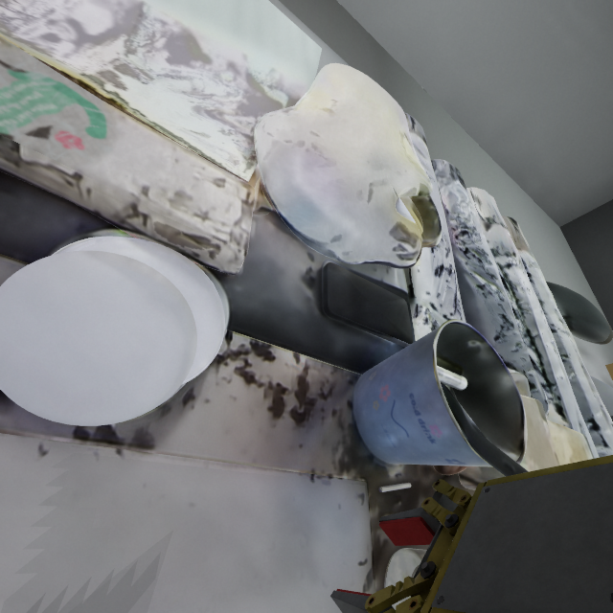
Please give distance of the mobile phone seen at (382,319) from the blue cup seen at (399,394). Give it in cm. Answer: The blue cup seen at (399,394) lies at a distance from the mobile phone seen at (382,319) of about 14.4 centimetres.
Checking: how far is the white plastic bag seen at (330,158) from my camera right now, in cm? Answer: The white plastic bag seen at (330,158) lies at roughly 44.3 centimetres from the camera.
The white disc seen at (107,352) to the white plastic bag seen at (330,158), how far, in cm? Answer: The Euclidean distance from the white disc seen at (107,352) to the white plastic bag seen at (330,158) measures 34.8 centimetres.
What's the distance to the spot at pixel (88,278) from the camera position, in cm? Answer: In this image, the depth of the spot at pixel (88,278) is roughly 25.8 centimetres.
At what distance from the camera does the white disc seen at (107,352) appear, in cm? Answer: In camera coordinates, the white disc seen at (107,352) has a depth of 24.4 centimetres.
